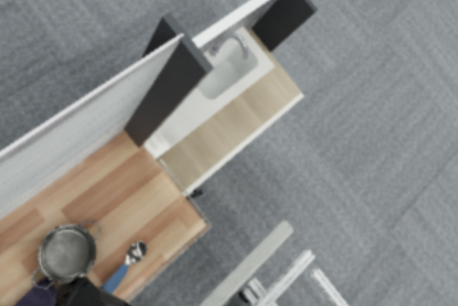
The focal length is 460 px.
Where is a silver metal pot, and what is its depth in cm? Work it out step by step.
Pixel: (67, 247)
Edge pixels: (39, 247), (94, 261)
Size in pixels = √((94 − 39)² + (261 − 247)²) = 57 px
Physical size ≈ 9.9 cm
Distance from the camera = focal length × physical size / size in pixels = 460 × 9.9 / 57 = 79.9 cm
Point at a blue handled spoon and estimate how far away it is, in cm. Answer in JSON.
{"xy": [136, 255], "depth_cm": 86.5}
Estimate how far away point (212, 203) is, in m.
1.570
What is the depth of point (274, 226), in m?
1.614
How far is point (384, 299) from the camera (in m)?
1.660
